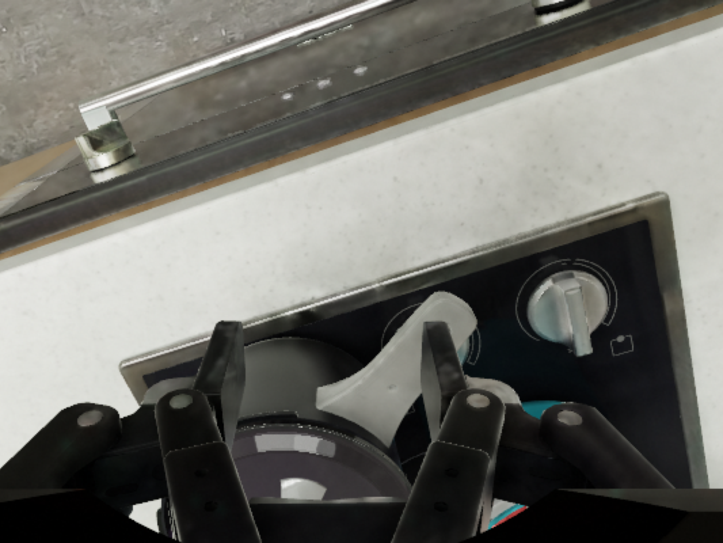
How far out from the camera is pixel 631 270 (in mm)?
352

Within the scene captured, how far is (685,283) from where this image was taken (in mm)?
362

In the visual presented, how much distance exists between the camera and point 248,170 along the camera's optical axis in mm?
458

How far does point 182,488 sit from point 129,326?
0.852 feet

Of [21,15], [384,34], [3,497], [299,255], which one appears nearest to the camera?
[3,497]

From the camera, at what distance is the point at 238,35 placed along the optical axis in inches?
44.19

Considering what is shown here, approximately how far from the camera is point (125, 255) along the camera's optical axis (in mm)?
339

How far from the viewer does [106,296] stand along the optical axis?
348 mm

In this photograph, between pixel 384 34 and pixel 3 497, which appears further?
pixel 384 34

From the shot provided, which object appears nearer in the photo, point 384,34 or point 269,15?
point 384,34

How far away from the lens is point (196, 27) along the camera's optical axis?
1114 mm

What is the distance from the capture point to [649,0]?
434 mm

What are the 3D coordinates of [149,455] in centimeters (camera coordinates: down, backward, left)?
(3.9, -14.0, 4.5)

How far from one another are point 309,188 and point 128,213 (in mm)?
190

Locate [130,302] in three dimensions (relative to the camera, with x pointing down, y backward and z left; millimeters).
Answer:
(16, -350, 123)

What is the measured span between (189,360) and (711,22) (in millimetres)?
313

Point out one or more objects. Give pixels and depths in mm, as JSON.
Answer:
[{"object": "hob knob", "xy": [555, 299], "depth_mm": 346}]

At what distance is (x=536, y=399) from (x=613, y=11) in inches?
10.02
